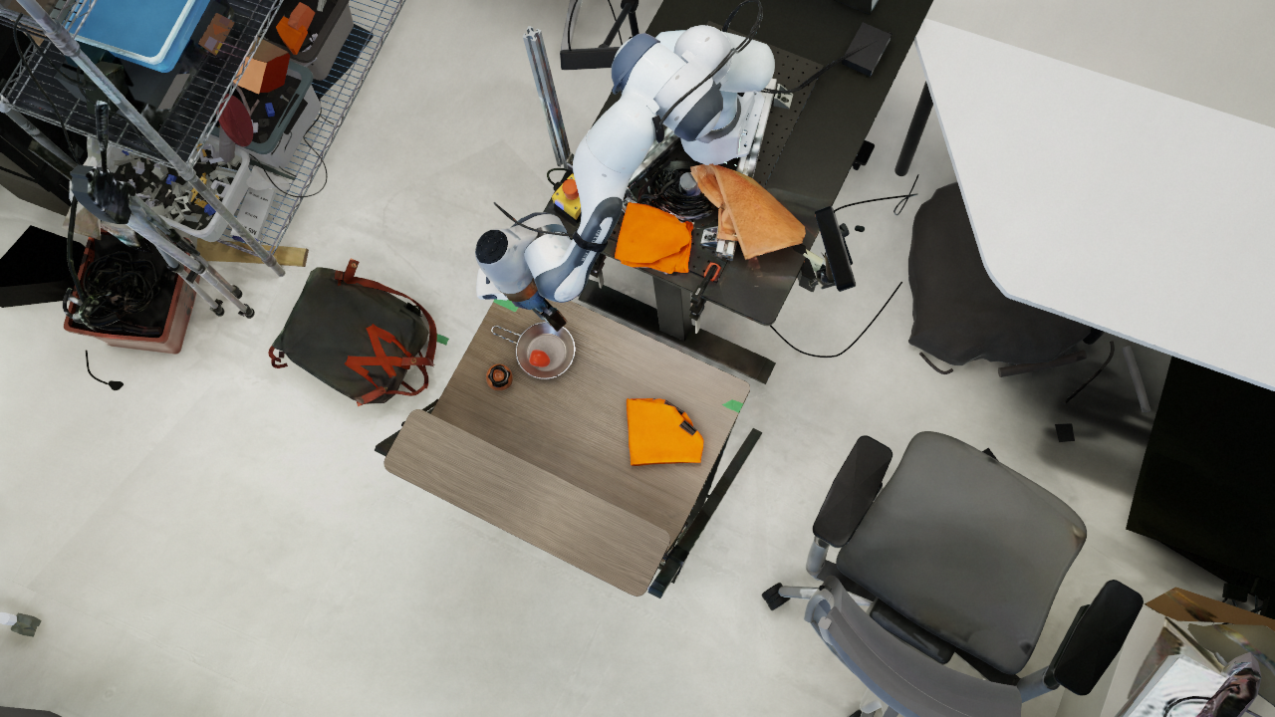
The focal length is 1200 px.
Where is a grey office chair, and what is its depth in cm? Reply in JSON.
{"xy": [944, 594], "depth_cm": 272.9}
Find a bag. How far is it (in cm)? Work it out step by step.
Location: (374, 355)
Edge pixels: (294, 304), (427, 365)
Size in the image = sqrt((427 - 294)^2 + (365 - 304)^2) = 146 px
Actual size: about 42.6 cm
Depth = focal length * actual size / size in the image = 1200 * 42.6 / 146 = 350.1 cm
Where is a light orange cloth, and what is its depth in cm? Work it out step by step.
Location: (763, 230)
Edge pixels: (717, 237), (762, 187)
Size in the image = sqrt((762 - 717)^2 + (237 - 187)^2) = 67 px
Actual size: about 16.1 cm
Depth = focal length * actual size / size in the image = 1200 * 16.1 / 67 = 288.4 cm
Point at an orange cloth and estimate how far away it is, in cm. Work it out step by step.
Location: (646, 240)
Edge pixels: (619, 232), (691, 245)
Size in the image = sqrt((691 - 619)^2 + (245 - 232)^2) = 73 px
Actual size: about 16.7 cm
Depth = focal length * actual size / size in the image = 1200 * 16.7 / 73 = 274.5 cm
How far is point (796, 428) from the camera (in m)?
3.36
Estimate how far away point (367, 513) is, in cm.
338.8
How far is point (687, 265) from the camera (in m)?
2.73
